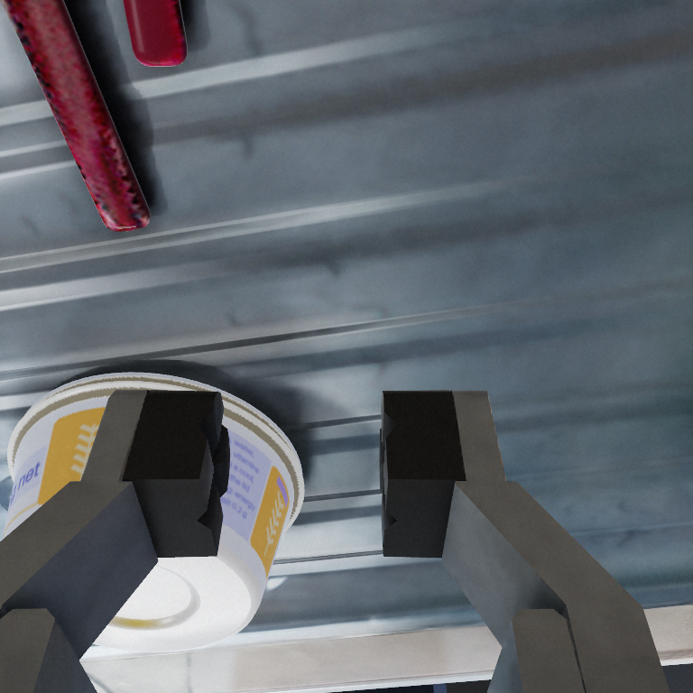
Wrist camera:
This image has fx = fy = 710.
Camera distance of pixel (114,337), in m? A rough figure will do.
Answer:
I'd estimate 0.23 m.
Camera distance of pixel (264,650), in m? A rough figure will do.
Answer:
I'd estimate 0.35 m.
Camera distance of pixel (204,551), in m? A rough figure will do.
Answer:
I'd estimate 0.10 m.
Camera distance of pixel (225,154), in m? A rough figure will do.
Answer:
I'd estimate 0.19 m.
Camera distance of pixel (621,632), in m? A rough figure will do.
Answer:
I'd estimate 0.07 m.
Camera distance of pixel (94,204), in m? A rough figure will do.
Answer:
I'd estimate 0.20 m.
